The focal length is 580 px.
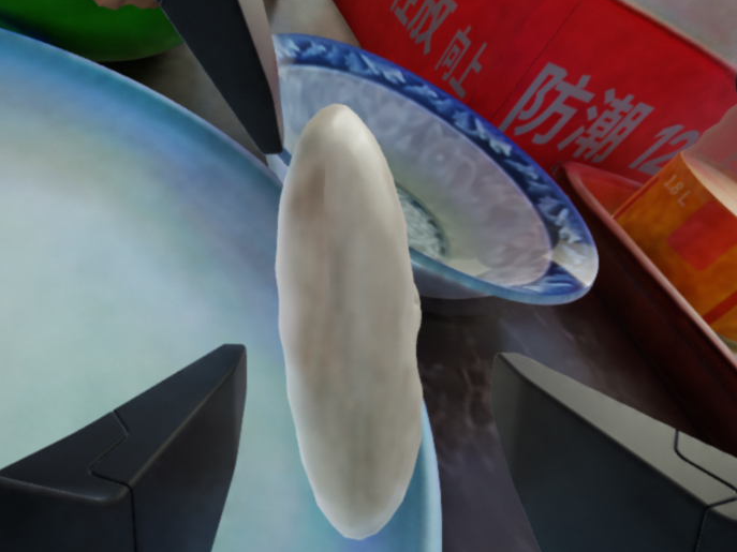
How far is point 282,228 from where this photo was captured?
0.348 ft

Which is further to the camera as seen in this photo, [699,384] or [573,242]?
[699,384]

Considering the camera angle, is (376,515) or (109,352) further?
(109,352)

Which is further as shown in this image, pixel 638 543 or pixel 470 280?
pixel 470 280

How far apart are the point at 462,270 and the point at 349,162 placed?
0.18 m

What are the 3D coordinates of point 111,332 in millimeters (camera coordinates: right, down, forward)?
(-75, 17, 165)

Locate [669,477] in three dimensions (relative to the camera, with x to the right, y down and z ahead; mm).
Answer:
(31, 21, 66)

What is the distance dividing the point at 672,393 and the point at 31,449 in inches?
12.05

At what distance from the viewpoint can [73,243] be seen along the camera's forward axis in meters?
0.18

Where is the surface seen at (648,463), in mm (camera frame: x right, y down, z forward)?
(30, 20, 69)

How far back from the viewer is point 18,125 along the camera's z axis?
0.647ft

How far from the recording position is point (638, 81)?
0.38m

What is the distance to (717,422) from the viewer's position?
30.6cm

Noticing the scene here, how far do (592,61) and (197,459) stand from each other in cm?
35.8

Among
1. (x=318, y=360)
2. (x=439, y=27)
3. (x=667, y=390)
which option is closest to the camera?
(x=318, y=360)

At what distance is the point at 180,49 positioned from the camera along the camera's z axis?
32.3cm

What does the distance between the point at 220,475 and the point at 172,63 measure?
0.910ft

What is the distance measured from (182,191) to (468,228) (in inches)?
5.95

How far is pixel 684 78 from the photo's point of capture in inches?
15.46

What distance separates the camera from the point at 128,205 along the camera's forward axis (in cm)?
20.3

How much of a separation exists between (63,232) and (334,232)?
12.7cm

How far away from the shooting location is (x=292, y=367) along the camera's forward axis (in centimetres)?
10.7

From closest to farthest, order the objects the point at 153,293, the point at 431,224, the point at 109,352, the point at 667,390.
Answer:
the point at 109,352
the point at 153,293
the point at 431,224
the point at 667,390
